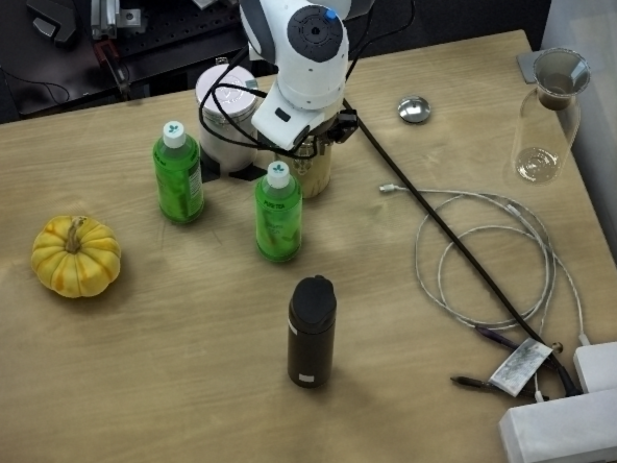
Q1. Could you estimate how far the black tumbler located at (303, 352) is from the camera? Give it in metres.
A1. About 2.02 metres.

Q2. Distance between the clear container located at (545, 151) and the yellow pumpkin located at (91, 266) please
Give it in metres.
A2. About 0.68 metres.

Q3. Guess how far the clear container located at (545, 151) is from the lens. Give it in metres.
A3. About 2.20 metres.

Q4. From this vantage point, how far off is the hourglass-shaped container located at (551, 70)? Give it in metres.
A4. About 2.14 metres.

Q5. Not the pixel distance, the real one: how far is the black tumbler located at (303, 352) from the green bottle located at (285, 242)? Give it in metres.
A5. About 0.21 metres.

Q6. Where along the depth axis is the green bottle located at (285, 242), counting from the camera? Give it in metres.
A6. About 2.17 metres.

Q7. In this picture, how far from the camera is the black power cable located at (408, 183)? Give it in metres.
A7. About 2.28 metres.

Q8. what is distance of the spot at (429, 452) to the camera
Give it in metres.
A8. About 2.08 metres.

